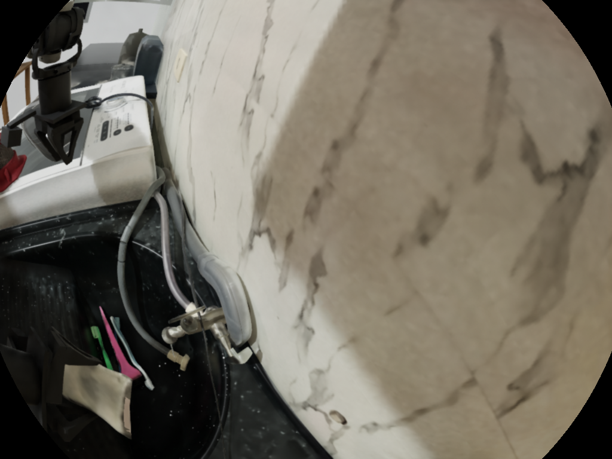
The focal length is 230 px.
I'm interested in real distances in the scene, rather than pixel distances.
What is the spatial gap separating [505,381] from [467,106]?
187 millimetres

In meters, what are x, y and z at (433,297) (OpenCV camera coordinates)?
(0.087, 0.046, 0.133)

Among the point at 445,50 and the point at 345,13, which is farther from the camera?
the point at 345,13

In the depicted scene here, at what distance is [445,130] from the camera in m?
0.110

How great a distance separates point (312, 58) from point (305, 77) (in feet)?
0.066

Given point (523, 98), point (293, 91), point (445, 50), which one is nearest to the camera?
point (523, 98)

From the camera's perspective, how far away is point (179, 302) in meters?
0.323

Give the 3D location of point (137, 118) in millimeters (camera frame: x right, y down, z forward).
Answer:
(-426, -281, 415)

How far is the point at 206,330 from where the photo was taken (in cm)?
38.6

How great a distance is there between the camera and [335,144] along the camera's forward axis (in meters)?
0.170

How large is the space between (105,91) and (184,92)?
0.435 meters

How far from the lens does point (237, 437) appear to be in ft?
0.809

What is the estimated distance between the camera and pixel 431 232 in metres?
0.129

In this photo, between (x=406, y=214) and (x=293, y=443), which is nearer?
(x=406, y=214)

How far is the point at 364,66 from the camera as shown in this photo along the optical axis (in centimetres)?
13.6

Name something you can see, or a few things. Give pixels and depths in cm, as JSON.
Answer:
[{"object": "pink dye brush", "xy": [125, 370], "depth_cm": 32.4}, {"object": "grey drain hose", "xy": [216, 272], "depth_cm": 29.2}, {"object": "beige sponge", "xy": [100, 383], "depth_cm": 14.1}, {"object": "metal tap", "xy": [214, 320], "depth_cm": 28.5}, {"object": "thin purplish-grey hose", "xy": [167, 260], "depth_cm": 34.7}]

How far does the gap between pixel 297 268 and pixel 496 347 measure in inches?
7.52

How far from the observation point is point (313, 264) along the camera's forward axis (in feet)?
0.692
